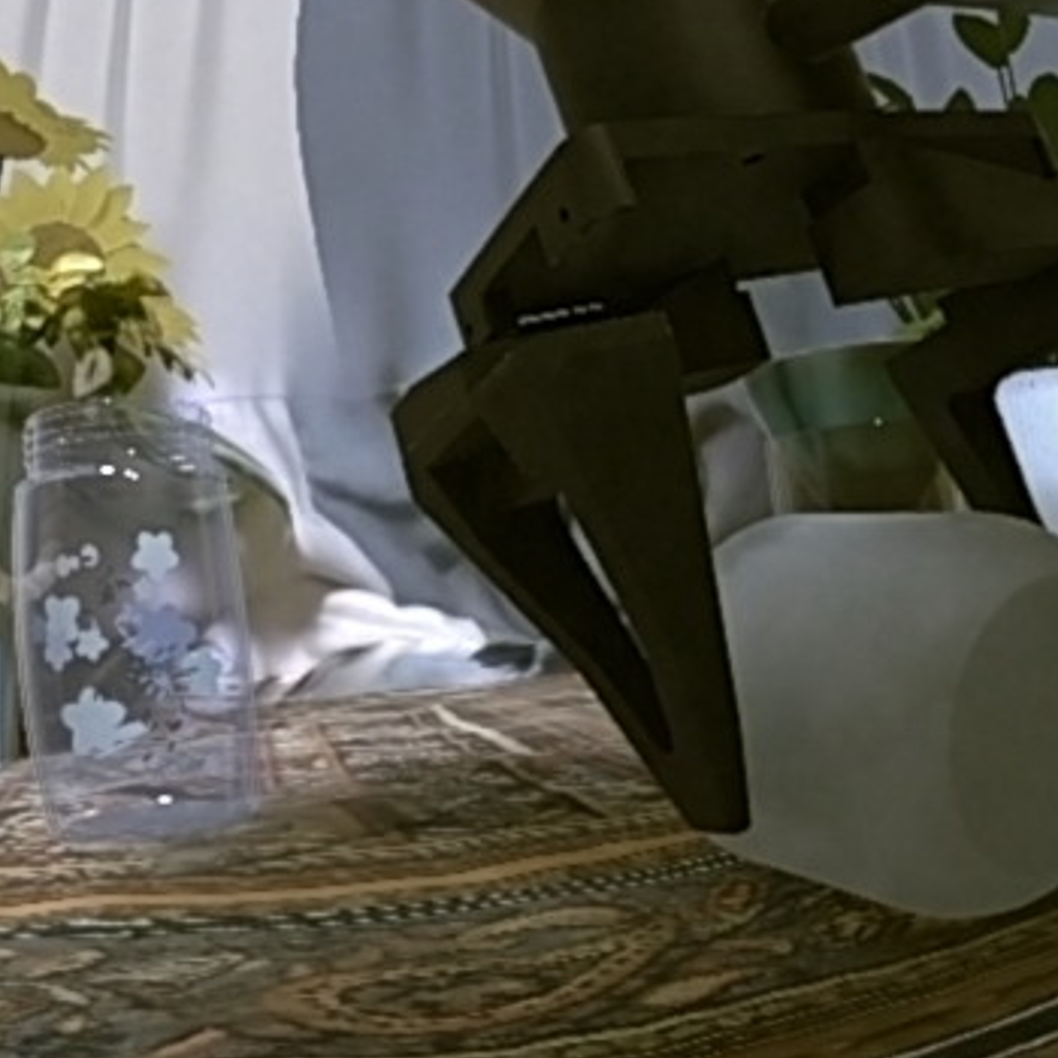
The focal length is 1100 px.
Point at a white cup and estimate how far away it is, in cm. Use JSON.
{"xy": [1005, 660], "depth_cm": 15.3}
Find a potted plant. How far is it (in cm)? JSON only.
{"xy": [1050, 107], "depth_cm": 52.6}
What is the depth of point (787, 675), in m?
0.166
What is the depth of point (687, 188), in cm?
16.4
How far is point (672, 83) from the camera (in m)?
0.168
